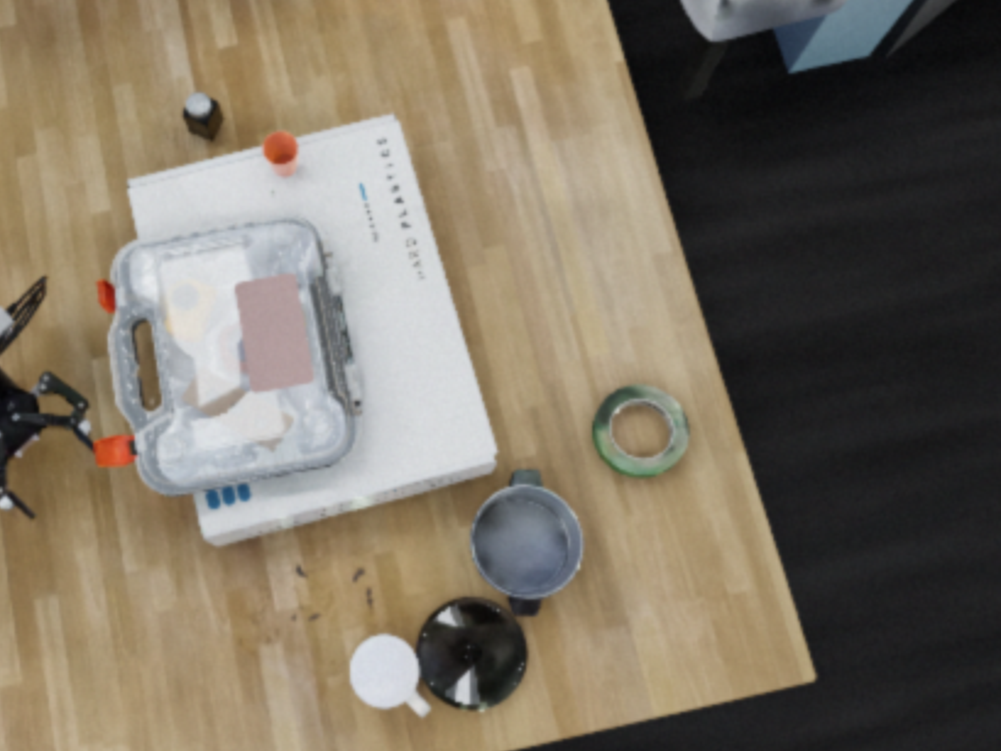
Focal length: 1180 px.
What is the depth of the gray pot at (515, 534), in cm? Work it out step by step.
Actual size ~ 12.7 cm
Edge pixels: (487, 499), (564, 586)
Size in pixels = sqrt((564 - 487)**2 + (586 - 499)**2) = 116 px
Distance = focal length * actual size / size in pixels = 1180 * 12.7 / 116 = 129.2 cm
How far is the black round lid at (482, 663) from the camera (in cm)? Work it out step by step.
Actual size ~ 12.0 cm
Edge pixels: (433, 614), (511, 692)
Size in pixels = sqrt((511 - 433)**2 + (692 - 614)**2) = 110 px
Distance = focal length * actual size / size in pixels = 1180 * 12.0 / 110 = 128.7 cm
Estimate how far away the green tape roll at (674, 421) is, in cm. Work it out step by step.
Actual size ~ 10.5 cm
Edge pixels: (606, 398), (672, 464)
Size in pixels = sqrt((672 - 606)**2 + (464 - 398)**2) = 93 px
Distance = focal length * actual size / size in pixels = 1180 * 10.5 / 93 = 133.2 cm
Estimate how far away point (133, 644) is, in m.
1.333
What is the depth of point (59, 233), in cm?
146.7
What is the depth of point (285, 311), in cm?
123.3
